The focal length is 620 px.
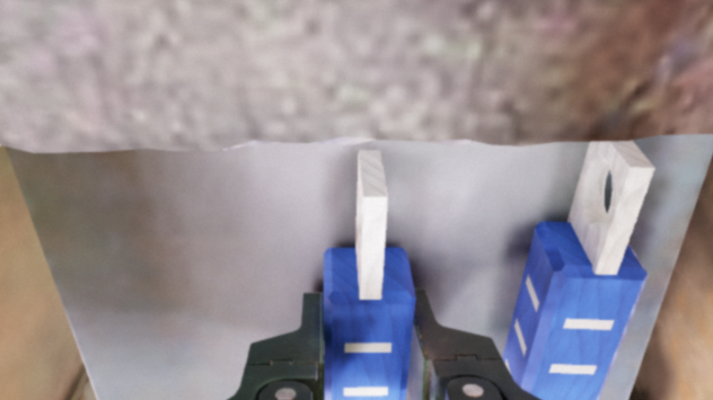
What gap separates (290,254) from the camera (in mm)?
160

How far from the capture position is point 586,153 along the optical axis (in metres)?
0.145

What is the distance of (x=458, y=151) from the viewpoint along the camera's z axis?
0.474 ft

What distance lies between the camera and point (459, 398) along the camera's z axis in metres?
0.115

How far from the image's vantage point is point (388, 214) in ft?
0.504

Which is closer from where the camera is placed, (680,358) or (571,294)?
(571,294)

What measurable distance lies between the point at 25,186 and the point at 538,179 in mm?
124

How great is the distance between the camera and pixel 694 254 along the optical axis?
0.248m

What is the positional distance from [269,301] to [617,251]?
0.088 metres

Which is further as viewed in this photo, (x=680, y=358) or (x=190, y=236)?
(x=680, y=358)

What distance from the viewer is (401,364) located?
0.149 m

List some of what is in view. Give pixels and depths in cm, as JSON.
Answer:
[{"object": "blue block", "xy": [588, 254], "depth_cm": 14.0}]

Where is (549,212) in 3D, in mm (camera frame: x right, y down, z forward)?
(47, 3, 153)

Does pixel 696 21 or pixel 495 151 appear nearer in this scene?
pixel 696 21

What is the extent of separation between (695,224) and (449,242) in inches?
5.53

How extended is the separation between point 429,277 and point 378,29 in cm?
13.6

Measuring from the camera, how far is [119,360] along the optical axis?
180mm

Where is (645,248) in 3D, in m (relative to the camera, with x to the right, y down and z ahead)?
(0.073, 0.012, 0.159)
